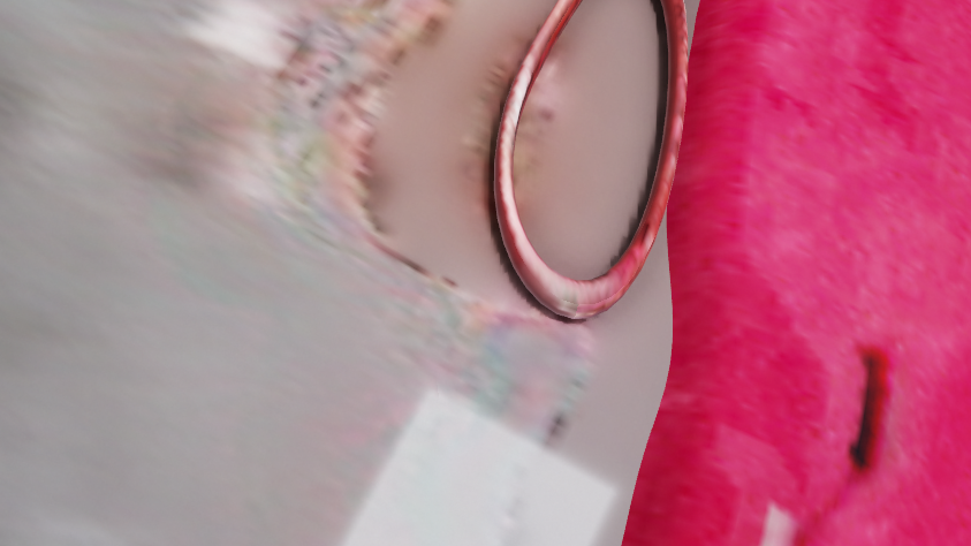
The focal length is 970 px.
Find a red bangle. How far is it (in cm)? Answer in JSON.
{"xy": [604, 290], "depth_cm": 19.9}
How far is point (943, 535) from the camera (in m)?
0.196
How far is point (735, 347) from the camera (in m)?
0.199
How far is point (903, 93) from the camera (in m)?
0.214
